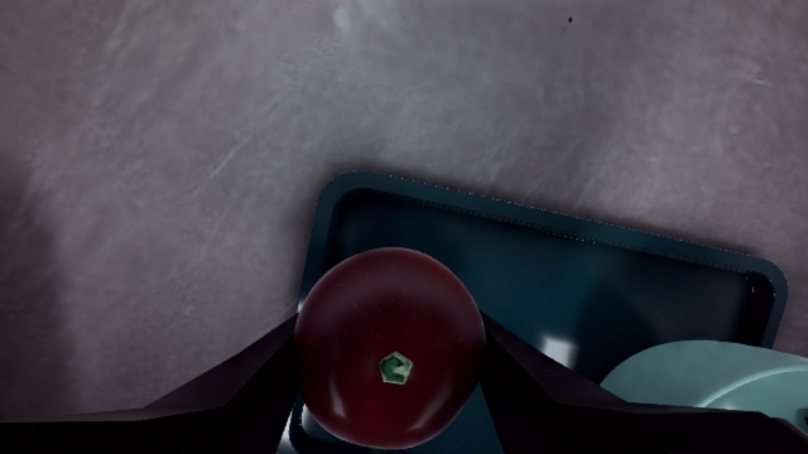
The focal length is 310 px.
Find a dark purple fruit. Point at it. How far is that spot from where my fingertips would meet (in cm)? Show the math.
Where the fingertips would meet: pixel (392, 317), depth ~ 12.4 cm
Dark purple fruit: pixel (408, 377), depth ~ 8.9 cm
Ahead = object depth - fingertip depth = 8.9 - 12.4 = -3.5 cm
Right of the fingertips ~ 0.6 cm
Down from the fingertips ~ 0.7 cm
Total distance = sqrt(ahead**2 + right**2 + down**2) = sqrt((-3.5)**2 + 0.6**2 + 0.7**2) = 3.6 cm
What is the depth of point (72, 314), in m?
0.16
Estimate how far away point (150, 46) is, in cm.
14.9
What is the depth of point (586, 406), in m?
0.06
